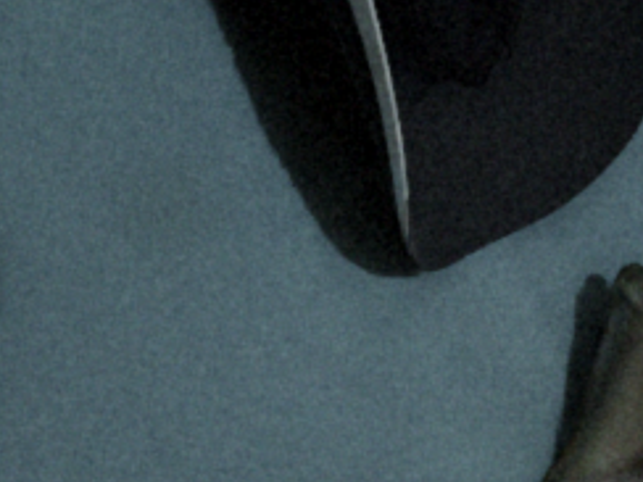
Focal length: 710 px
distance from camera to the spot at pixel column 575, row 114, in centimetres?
24.1 centimetres
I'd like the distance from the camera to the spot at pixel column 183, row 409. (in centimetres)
19.0 centimetres
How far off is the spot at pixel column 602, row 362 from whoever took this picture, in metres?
0.236 metres
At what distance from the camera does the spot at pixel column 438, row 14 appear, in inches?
8.1 inches
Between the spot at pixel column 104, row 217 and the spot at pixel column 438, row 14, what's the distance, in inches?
4.0 inches
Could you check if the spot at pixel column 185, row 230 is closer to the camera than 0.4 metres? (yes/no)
yes
